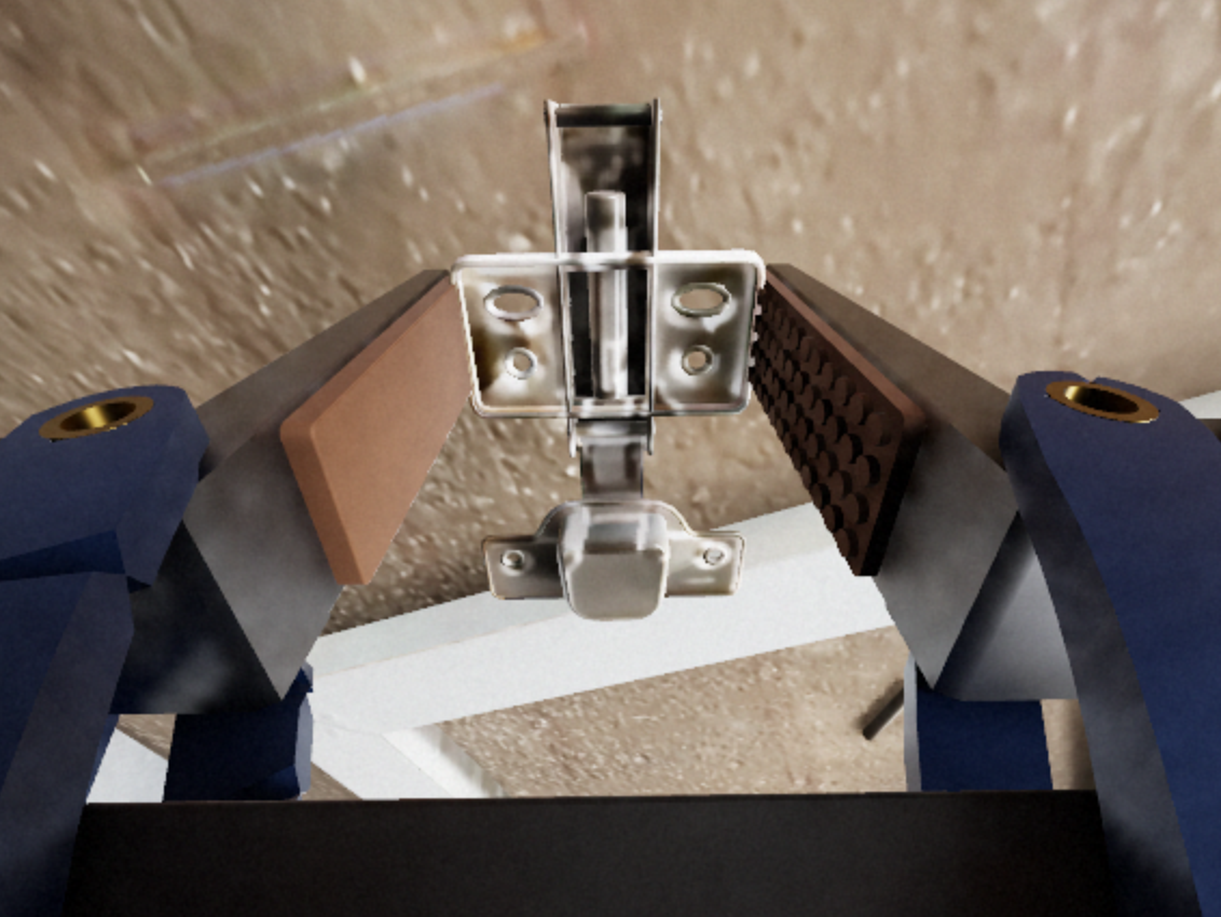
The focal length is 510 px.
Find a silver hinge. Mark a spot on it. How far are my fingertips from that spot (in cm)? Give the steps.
Where the fingertips would meet: at (608, 318), depth ≈ 9.9 cm
Silver hinge: at (592, 292), depth ≈ 9.0 cm
Forward = object depth − fingertip depth = 9.0 − 9.9 = -0.9 cm
Right of the fingertips ≈ -0.3 cm
Down from the fingertips ≈ -0.4 cm
Distance = √(forward² + right² + down²) = √((-0.9)² + (-0.3)² + (-0.4)²) = 1.0 cm
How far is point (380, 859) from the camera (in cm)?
1.7
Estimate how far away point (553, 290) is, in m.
0.088
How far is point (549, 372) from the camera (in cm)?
9.6
